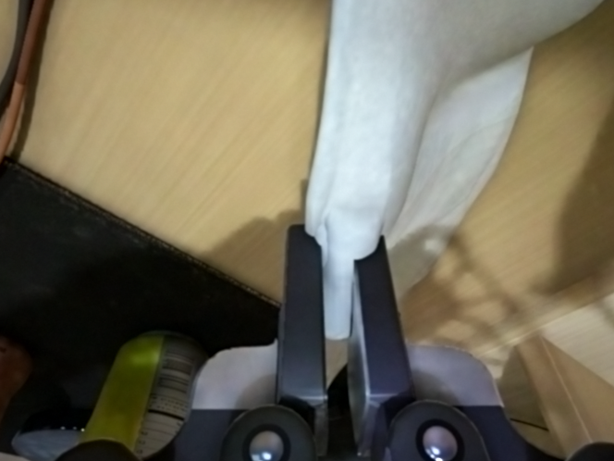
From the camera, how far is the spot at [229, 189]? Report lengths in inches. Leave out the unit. 8.3
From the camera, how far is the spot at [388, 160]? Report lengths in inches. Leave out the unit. 2.8
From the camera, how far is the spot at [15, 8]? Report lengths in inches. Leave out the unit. 6.0
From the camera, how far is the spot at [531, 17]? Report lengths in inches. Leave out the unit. 3.5
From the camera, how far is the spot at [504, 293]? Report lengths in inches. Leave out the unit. 10.7
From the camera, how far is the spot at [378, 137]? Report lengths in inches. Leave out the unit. 2.7
